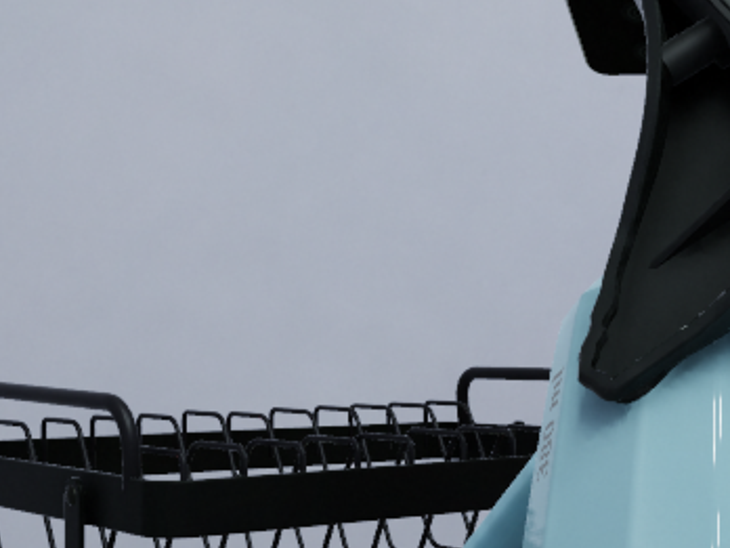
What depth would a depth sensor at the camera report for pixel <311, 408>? 1018 millimeters
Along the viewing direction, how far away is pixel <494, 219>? 1023 millimeters
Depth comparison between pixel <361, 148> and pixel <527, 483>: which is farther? pixel <361, 148>
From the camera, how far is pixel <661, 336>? 400 millimeters
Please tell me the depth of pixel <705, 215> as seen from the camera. 404 millimeters
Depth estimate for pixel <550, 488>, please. 404 millimeters
